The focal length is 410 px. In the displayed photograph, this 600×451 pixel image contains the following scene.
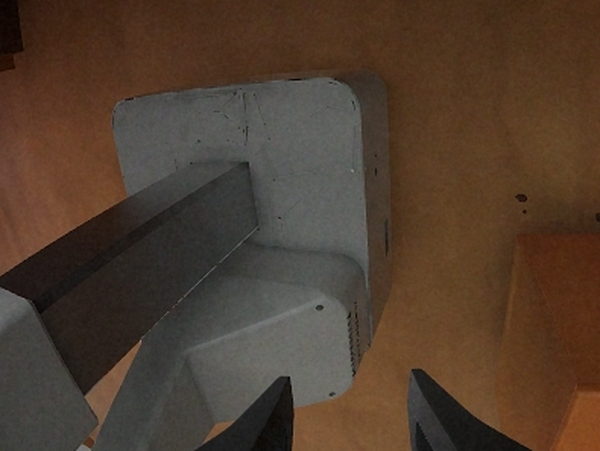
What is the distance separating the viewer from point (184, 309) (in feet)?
1.96

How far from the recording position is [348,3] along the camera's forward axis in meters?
0.69

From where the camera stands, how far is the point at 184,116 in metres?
0.66

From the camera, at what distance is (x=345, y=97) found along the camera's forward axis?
537 mm

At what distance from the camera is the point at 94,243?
0.42m

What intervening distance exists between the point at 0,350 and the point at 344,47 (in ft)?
2.39

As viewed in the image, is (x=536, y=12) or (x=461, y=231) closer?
(x=536, y=12)

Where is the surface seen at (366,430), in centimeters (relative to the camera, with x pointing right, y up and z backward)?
(20.1, -67.4, -120.6)

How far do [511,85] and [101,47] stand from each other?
1.03m

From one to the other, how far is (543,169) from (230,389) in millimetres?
685

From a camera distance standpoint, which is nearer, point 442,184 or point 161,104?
point 161,104

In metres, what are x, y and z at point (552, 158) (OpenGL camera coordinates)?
(0.477, 0.128, -0.662)

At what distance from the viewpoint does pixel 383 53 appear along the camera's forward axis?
2.336ft

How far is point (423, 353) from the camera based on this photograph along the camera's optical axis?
38.49 inches

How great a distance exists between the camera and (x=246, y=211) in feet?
2.14

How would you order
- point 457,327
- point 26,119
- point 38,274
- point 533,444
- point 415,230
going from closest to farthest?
1. point 38,274
2. point 533,444
3. point 415,230
4. point 457,327
5. point 26,119

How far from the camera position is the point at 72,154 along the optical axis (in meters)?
1.19

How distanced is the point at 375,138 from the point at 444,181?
0.735 ft

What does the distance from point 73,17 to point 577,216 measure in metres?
1.40

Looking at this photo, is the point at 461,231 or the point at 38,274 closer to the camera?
the point at 38,274

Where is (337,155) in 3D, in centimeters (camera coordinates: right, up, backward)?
(5.4, 10.0, -57.7)

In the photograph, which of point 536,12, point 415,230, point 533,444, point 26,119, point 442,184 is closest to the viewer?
point 533,444

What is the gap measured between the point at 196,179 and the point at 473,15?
55.3cm
